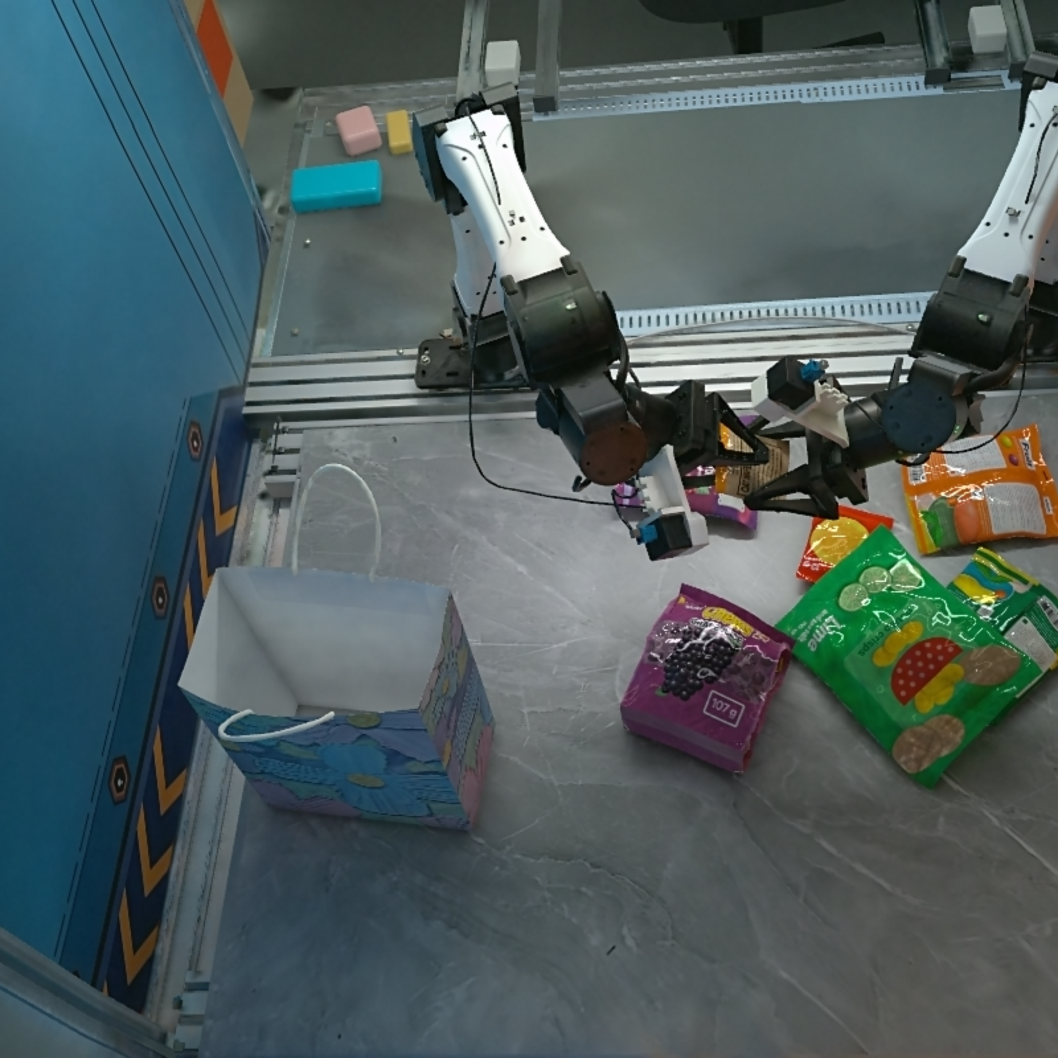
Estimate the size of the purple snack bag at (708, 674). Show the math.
True size ~ 16.0 cm
Endpoints: (678, 749), (736, 605)
Size in pixels = sqrt((736 - 678)**2 + (749 - 605)**2) = 155 px
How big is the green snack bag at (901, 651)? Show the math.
True size ~ 21.9 cm
Endpoints: (822, 575), (982, 728)
Size in pixels = sqrt((982 - 822)**2 + (728 - 575)**2) = 221 px
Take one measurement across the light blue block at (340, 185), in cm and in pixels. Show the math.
True size ~ 12.1 cm
Endpoints: (291, 191), (382, 181)
Size in pixels = sqrt((382 - 291)**2 + (191 - 181)**2) = 92 px
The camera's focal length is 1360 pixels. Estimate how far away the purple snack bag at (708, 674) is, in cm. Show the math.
Depth = focal length * true size / size in pixels = 1360 * 16.0 / 155 = 140.4 cm
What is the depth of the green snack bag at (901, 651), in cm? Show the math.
Depth = focal length * true size / size in pixels = 1360 * 21.9 / 221 = 134.8 cm
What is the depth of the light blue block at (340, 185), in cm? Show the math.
Depth = focal length * true size / size in pixels = 1360 * 12.1 / 92 = 178.9 cm
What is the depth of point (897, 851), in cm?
125.1
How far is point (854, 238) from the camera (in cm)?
167.5
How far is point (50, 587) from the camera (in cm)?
114.6
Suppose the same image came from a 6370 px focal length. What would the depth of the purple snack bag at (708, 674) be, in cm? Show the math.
Depth = focal length * true size / size in pixels = 6370 * 16.0 / 155 = 657.5 cm
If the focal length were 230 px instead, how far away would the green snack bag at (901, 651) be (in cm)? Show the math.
Depth = focal length * true size / size in pixels = 230 * 21.9 / 221 = 22.8 cm
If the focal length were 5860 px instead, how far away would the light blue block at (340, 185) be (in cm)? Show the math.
Depth = focal length * true size / size in pixels = 5860 * 12.1 / 92 = 770.7 cm
